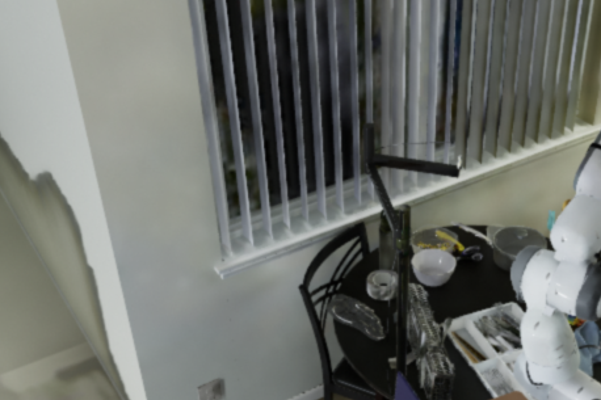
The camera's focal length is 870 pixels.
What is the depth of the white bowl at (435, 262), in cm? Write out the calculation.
Actual size ≈ 15.9 cm
Edges: (412, 267), (455, 267)
Size in pixels = 455 − 412 = 43 px
Depth = focal length × actual size ÷ size in pixels = 870 × 15.9 ÷ 43 = 321.7 cm
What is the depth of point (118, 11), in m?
2.43
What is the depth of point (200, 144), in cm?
279.3
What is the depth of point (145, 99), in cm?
260.6
